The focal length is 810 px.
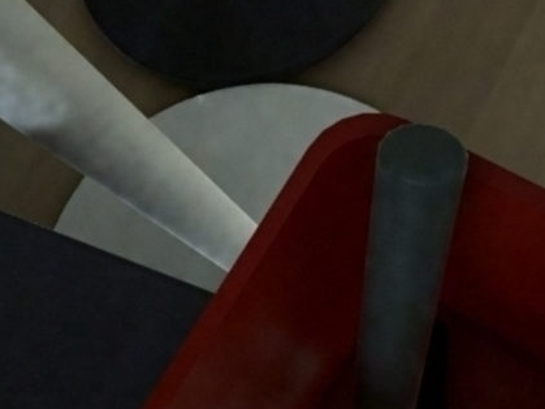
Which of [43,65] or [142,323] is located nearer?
[142,323]

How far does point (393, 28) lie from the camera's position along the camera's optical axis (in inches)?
28.17

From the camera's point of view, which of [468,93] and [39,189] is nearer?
[468,93]

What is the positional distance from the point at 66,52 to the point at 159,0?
0.45 m

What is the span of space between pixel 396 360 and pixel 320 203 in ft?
0.13

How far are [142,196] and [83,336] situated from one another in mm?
142

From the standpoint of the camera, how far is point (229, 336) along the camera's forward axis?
0.16 m

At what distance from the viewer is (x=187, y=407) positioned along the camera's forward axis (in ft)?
0.51

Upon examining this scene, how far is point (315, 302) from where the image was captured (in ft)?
0.62

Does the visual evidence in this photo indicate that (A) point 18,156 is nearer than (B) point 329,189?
No

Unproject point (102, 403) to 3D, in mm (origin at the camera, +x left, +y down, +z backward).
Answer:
(53, 61, -249)

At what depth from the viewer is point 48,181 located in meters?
0.74

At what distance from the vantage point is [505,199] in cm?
15.0

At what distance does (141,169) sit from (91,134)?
0.158 ft

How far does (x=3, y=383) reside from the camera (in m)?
0.26

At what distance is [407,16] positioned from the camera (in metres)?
0.72

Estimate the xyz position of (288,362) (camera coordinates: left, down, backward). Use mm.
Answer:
(-4, 38, -194)
